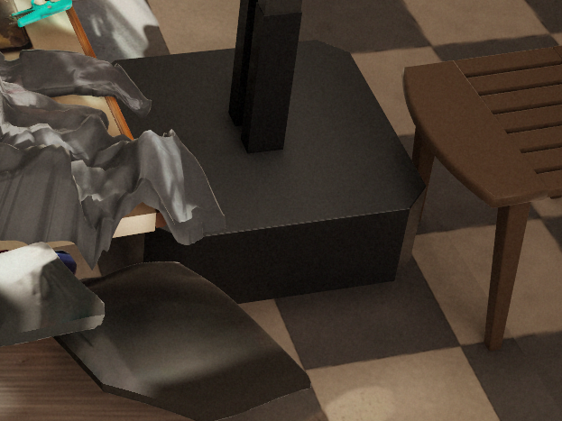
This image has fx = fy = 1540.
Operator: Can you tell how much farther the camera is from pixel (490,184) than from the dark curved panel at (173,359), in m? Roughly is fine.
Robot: 1.0
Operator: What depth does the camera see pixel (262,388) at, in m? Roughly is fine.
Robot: 2.0
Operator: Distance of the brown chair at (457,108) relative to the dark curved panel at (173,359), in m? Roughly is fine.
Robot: 1.3
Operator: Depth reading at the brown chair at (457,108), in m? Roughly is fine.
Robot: 3.1
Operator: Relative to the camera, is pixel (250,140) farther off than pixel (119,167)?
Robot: Yes.
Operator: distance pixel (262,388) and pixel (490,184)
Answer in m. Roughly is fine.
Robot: 1.1
